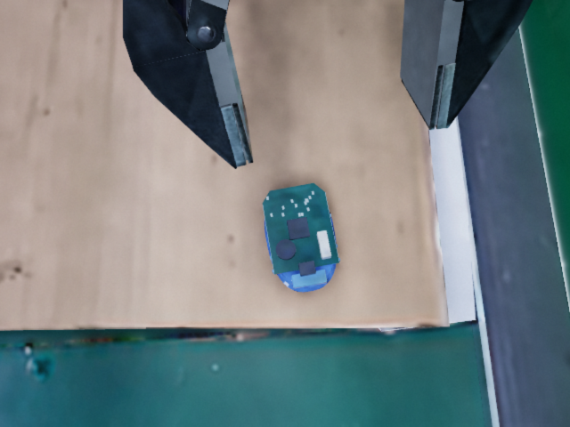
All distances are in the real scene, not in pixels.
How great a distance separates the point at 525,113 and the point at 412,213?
7.9 centimetres

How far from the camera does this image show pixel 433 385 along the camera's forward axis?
0.678 feet

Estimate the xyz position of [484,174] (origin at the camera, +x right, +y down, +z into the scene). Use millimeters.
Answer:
(95, -19, 229)

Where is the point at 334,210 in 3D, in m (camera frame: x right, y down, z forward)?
(0.023, -0.001, 0.220)

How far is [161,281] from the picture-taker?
0.709 ft

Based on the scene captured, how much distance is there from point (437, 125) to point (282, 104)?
0.112 metres

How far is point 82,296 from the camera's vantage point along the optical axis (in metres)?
0.216

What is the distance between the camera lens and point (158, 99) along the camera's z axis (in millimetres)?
117

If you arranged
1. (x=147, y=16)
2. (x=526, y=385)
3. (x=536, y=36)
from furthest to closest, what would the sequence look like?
(x=536, y=36) > (x=526, y=385) > (x=147, y=16)

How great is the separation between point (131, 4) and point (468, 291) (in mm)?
180

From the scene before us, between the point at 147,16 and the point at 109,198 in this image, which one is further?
the point at 109,198

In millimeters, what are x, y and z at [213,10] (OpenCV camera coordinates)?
(-16, -44, 104)

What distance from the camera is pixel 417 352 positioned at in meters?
0.210

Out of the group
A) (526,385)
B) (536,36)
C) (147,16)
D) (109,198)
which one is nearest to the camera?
(147,16)

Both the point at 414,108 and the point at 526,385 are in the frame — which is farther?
the point at 414,108

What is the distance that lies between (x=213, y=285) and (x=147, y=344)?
4.1 centimetres

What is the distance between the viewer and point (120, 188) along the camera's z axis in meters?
0.228

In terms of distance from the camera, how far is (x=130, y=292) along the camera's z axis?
0.215 m

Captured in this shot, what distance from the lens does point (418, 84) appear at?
139 mm

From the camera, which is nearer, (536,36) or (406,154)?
(406,154)

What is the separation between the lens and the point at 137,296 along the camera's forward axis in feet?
0.705

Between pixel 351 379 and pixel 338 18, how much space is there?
0.177 meters

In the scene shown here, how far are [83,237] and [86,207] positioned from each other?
0.047 feet
